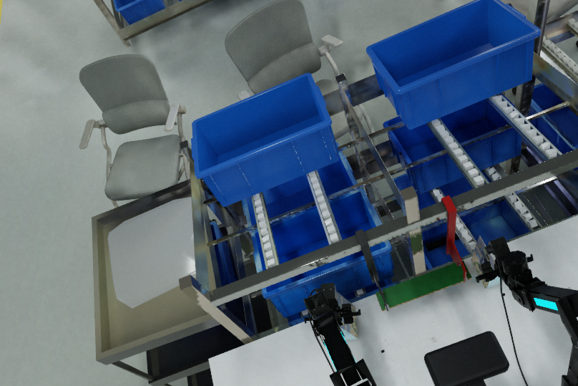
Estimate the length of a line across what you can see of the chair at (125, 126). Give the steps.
Actual size: about 61.2 cm
Opposite edges: (79, 144), (180, 105)
Size in the image = sqrt((180 - 79)^2 + (144 - 105)^2) = 108 px
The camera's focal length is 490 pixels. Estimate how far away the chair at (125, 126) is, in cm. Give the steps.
Depth = focal length * actual size / size in the image = 490 * 61.2 / 108 = 277.7 cm
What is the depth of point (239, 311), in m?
2.135
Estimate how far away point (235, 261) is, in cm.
218.5
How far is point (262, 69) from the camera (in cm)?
262.8
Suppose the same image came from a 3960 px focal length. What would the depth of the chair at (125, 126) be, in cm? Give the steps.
Depth = focal length * actual size / size in the image = 3960 * 61.2 / 108 = 2244.0 cm
